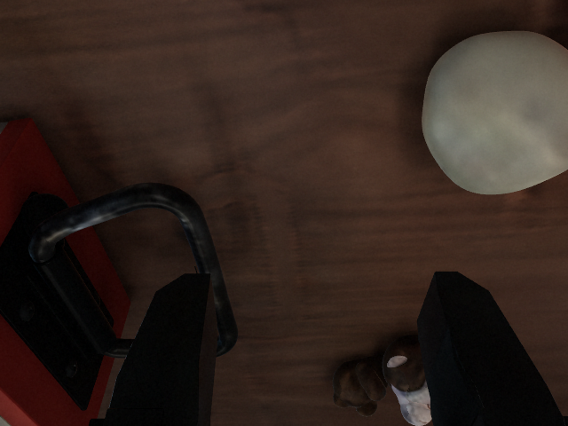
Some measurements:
Relative to my fingertips, how far to the side is the point at 275,257?
1.3 centimetres left.
The gripper must shift which way to line up with the point at 337,338, left or right?
Right.
Determine if the end effector, advanced 20 centimetres along its pointing direction, would still be short of the point at 337,338.
No.
What's the lateral misalignment of the point at 287,372 relative to the jaws?
0.7 centimetres left.
How far ahead, along the approach direction, is the point at 275,257 from the gripper fingers?
Approximately 8.4 centimetres.
